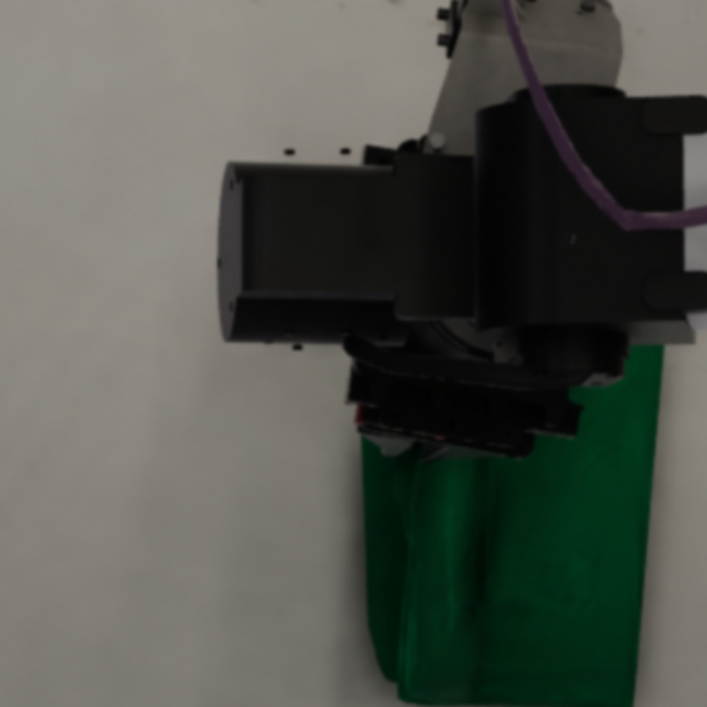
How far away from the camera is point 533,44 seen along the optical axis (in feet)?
4.355

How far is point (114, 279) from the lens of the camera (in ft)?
4.908

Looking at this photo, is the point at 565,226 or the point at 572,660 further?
the point at 572,660

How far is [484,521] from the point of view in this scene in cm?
146.1

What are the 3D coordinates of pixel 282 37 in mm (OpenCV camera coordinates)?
(-27, -120, 1506)

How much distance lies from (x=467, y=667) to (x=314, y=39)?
246 mm

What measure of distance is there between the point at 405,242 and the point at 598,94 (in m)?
0.078

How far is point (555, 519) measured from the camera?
4.821 ft

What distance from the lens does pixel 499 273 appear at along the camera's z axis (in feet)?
3.797

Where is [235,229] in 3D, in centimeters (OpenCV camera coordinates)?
(-3.6, -3.8, 121.7)

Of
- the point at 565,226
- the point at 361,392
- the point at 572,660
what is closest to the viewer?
the point at 565,226

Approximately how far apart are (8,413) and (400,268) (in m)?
0.328

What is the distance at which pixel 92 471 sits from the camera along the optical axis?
1487mm

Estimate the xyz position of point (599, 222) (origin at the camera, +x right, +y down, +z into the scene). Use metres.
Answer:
(0.071, -0.038, 1.147)

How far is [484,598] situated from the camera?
146.6 cm

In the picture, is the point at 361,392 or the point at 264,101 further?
the point at 264,101

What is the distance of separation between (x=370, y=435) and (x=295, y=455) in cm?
14.2

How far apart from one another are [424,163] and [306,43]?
1.018 ft

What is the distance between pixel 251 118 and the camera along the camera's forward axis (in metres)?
1.503

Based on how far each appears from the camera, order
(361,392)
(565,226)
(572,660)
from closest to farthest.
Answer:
(565,226) → (361,392) → (572,660)

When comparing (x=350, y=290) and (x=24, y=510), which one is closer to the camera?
(x=350, y=290)

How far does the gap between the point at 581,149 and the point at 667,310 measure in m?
0.054

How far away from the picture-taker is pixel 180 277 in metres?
1.496
